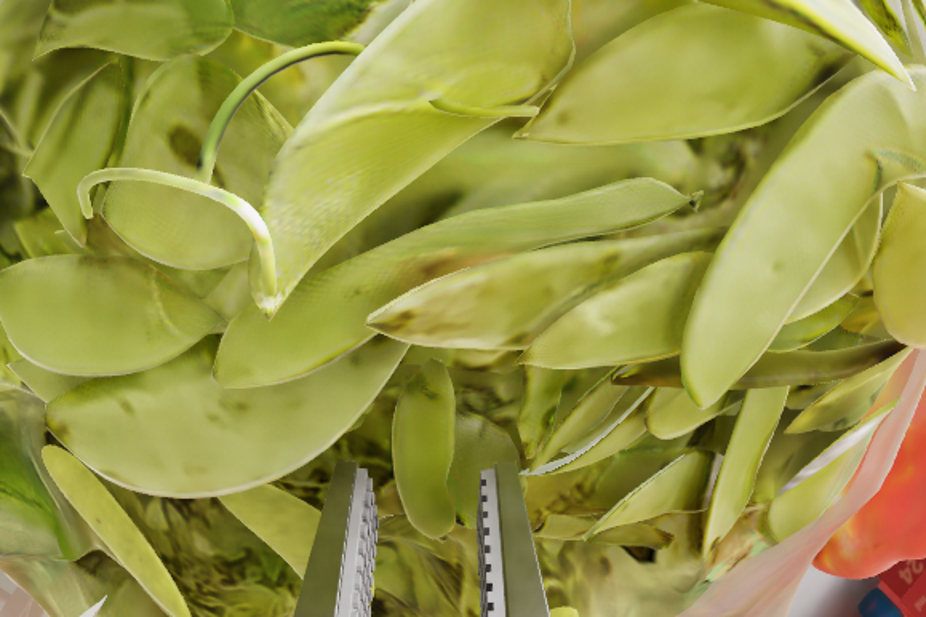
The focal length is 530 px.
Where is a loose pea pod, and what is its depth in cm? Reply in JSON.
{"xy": [416, 413], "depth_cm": 10.8}
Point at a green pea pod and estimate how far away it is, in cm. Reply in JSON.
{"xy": [59, 469], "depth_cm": 15.3}
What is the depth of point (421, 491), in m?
0.120
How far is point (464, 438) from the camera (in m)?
0.124
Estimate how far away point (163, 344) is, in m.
0.081
